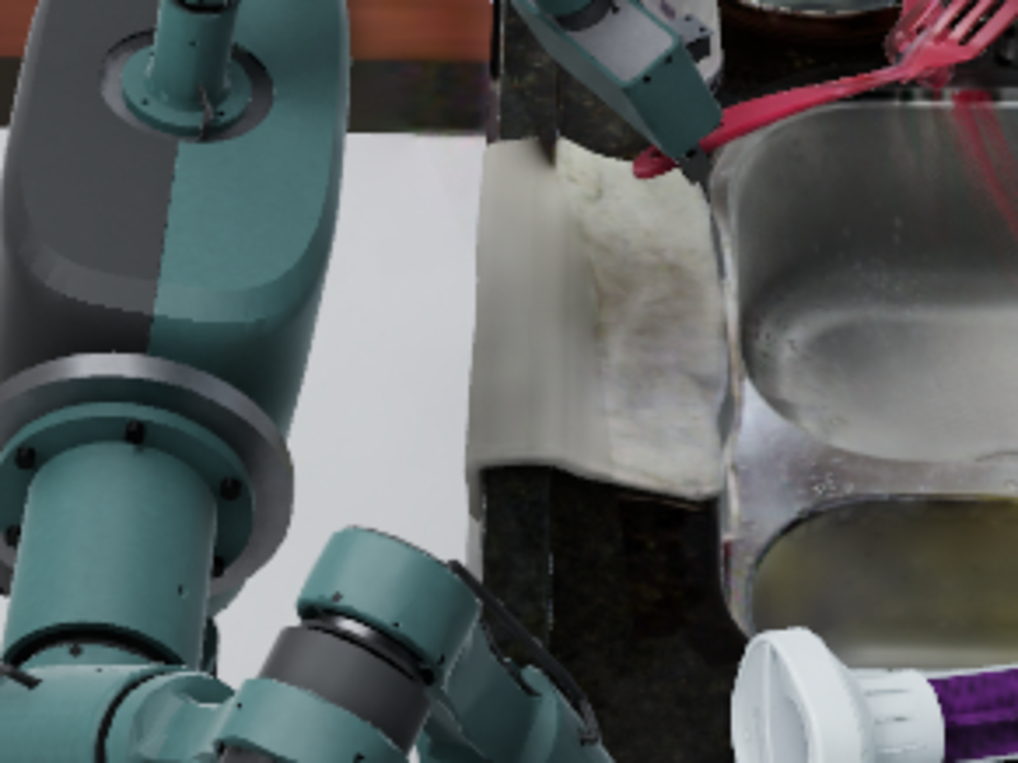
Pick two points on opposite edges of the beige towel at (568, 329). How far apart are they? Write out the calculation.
Physical size ~ 16.4 cm
Edges: (472, 329), (727, 329)
Size in pixels = 727 - 472 = 255 px
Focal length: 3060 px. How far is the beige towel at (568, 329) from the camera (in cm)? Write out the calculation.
Depth = focal length * physical size / size in pixels = 3060 * 16.4 / 255 = 196.8 cm
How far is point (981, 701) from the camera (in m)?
1.691
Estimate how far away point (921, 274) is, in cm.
225.5
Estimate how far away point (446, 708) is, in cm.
110.3
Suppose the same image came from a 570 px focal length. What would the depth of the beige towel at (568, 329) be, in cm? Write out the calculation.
Depth = focal length * physical size / size in pixels = 570 * 16.4 / 255 = 36.7 cm
